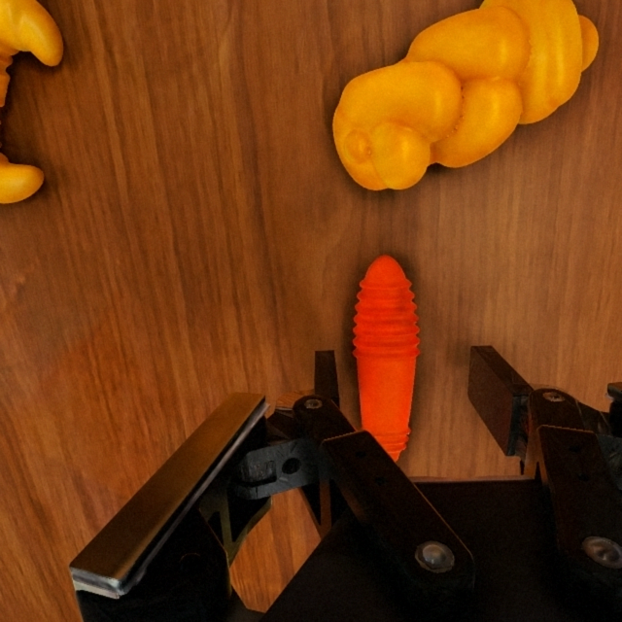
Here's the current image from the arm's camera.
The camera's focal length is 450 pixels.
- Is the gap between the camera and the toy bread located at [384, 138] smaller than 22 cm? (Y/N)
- Y.
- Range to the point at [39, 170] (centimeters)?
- 15.1 cm or so.
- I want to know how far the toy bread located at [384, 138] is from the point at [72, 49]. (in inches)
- It's about 4.1 in.
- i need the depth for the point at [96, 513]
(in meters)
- Its depth is about 0.203 m.
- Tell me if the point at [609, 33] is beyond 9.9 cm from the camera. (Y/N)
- Y.
